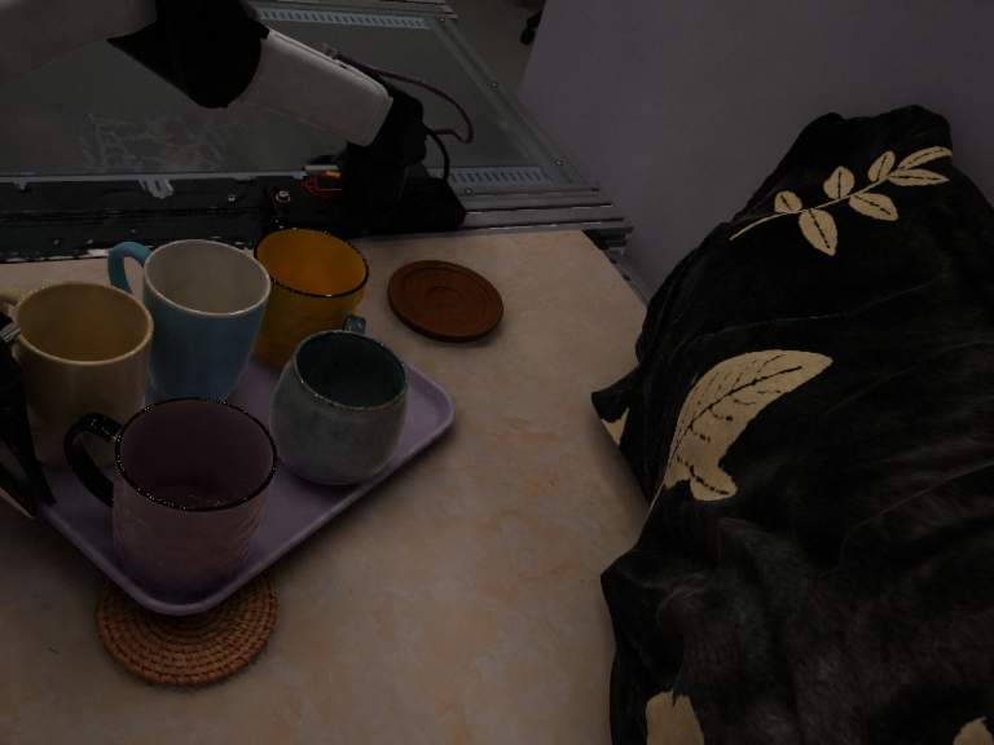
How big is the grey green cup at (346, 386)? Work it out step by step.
Actual size ≈ 11.1 cm
Endpoints: (315, 480), (364, 333)
Apparent size = √((364 − 315)² + (480 − 333)²) = 155 px
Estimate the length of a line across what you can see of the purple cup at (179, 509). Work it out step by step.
Actual size ≈ 11.7 cm
Endpoints: (161, 400), (194, 592)
Apparent size = √((194 − 161)² + (592 − 400)²) = 195 px
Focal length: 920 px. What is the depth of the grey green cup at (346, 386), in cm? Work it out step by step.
Distance from the camera = focal length × actual size / apparent size = 920 × 11.1 / 155 = 65.9 cm
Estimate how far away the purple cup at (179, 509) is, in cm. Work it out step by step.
Distance from the camera = focal length × actual size / apparent size = 920 × 11.7 / 195 = 55.2 cm
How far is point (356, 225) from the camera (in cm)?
90.4
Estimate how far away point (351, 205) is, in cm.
90.0
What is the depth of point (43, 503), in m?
0.56
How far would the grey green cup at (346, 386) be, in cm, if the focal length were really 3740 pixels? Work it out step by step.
Distance from the camera = focal length × actual size / apparent size = 3740 × 11.1 / 155 = 267.8 cm
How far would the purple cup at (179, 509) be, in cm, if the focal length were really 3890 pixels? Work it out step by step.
Distance from the camera = focal length × actual size / apparent size = 3890 × 11.7 / 195 = 233.4 cm
